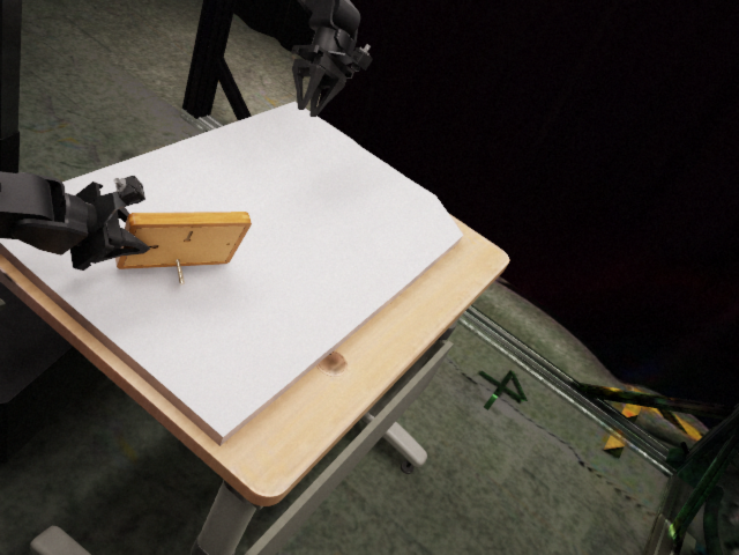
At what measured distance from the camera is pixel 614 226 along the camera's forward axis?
2.356 m

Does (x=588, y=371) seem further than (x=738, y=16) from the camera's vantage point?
Yes

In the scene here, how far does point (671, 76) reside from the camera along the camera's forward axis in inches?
81.96

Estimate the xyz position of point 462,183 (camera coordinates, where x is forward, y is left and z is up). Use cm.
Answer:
(264.3, -35.1, 35.5)

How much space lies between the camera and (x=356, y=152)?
1.520m

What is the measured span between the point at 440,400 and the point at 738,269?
102.2 centimetres

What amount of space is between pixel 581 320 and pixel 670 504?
2.388 feet

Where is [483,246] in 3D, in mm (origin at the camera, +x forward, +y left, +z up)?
(1455, -236, 64)

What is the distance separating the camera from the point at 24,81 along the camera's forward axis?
2564mm

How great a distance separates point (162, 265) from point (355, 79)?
76.37 inches

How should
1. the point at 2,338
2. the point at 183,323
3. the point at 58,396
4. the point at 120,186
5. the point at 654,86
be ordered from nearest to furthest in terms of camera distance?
the point at 120,186, the point at 183,323, the point at 2,338, the point at 58,396, the point at 654,86

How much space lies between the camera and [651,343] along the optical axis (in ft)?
7.746

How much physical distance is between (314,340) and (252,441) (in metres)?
0.199

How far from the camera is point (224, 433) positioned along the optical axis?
88.7 cm

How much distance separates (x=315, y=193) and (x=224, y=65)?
4.799 ft

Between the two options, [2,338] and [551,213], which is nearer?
[2,338]

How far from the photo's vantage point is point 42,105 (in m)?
2.492

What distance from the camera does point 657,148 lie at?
2.191m

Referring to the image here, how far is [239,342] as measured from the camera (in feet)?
3.300

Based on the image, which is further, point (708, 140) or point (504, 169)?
point (504, 169)

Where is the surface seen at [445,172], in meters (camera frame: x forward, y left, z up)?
(2.707, -0.292, 0.404)

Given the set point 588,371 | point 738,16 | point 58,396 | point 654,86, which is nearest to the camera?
point 58,396

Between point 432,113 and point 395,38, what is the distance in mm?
311
